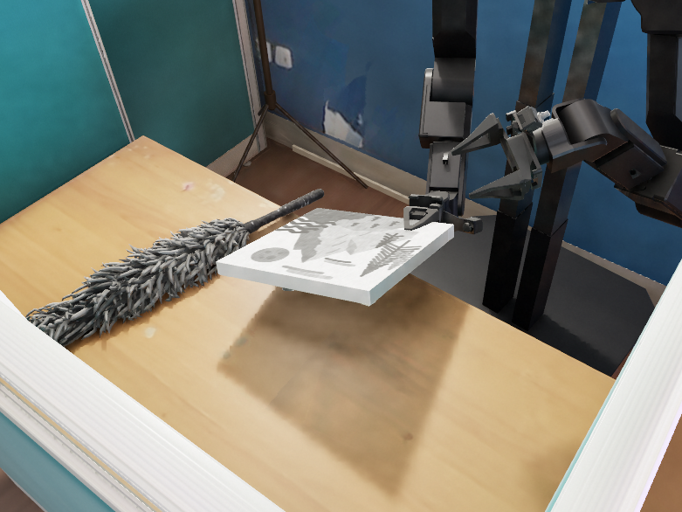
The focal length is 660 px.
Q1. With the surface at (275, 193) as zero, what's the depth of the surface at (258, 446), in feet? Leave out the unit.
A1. -5.1

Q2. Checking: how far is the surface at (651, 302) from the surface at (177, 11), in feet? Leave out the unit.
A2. 5.5

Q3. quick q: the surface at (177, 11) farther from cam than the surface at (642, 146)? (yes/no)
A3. Yes.

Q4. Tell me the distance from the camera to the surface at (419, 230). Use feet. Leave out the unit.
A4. 3.8

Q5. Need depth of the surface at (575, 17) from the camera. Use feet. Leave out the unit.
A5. 5.5

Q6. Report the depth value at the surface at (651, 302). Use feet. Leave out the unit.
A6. 6.0

